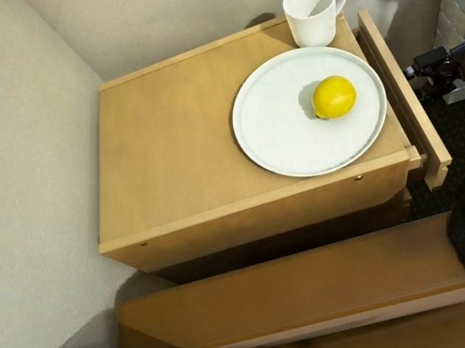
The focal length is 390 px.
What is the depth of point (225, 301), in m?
0.619
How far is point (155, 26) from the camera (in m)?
0.912
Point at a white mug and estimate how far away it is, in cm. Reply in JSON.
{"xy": [317, 2], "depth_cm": 74.0}
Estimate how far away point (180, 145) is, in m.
0.742
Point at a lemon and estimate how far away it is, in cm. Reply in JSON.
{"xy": [340, 98], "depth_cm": 61.8}
